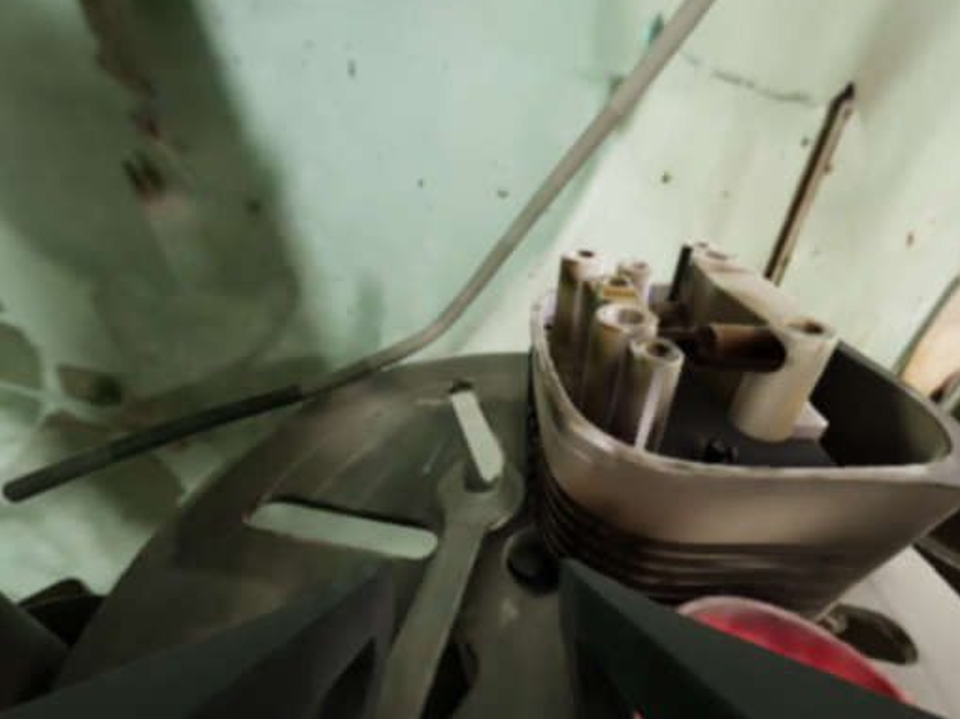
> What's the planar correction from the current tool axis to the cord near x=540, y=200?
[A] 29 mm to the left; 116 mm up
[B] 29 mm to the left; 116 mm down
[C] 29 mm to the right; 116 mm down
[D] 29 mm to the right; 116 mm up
[D]
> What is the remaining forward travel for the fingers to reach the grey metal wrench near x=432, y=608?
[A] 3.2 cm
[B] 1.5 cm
[A]
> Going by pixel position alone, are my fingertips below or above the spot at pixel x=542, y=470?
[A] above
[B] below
[B]
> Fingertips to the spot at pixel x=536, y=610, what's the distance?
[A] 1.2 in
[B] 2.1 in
[B]
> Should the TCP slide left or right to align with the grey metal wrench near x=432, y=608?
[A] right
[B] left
[B]
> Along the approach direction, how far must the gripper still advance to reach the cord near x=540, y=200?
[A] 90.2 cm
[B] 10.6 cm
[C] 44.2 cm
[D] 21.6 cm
[B]
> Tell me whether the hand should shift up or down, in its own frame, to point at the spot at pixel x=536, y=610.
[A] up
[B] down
[B]
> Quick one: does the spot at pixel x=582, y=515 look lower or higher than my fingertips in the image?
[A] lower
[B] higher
[B]
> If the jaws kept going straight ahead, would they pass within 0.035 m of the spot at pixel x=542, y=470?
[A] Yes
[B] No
[A]
